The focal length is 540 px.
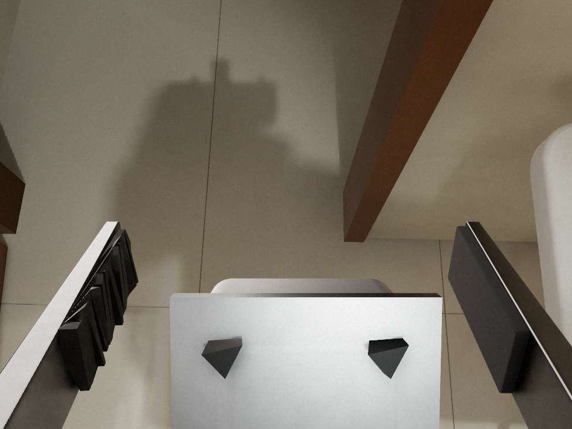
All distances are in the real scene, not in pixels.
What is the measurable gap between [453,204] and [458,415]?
48.2 centimetres

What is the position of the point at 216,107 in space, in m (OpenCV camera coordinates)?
(-0.189, -0.289, 1.462)

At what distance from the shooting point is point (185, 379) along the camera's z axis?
5.4 cm

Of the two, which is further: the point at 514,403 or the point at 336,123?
the point at 336,123

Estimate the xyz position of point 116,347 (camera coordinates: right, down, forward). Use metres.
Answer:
(-0.390, 0.306, 1.247)

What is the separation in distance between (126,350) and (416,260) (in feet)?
2.370

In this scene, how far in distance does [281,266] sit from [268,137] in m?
0.353

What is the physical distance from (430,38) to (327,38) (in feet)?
3.252

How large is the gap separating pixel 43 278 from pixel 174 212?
13.63 inches

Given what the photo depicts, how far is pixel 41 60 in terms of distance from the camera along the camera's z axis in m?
1.502

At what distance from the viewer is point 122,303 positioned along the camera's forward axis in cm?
15.1

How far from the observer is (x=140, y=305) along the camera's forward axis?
50.39 inches

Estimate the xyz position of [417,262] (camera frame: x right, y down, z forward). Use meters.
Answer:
(0.324, 0.118, 1.326)

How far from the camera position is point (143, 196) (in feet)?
4.501

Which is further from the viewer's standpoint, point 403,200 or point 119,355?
point 119,355

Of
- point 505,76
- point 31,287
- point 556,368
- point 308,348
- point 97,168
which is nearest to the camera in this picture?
point 308,348

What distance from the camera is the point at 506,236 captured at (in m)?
1.317

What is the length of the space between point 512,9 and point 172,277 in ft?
3.173

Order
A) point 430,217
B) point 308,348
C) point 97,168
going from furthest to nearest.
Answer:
point 97,168, point 430,217, point 308,348

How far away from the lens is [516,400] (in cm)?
12.4

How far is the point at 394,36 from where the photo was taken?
0.782 meters

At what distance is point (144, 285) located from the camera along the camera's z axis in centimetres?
129.6

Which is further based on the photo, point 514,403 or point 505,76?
point 514,403
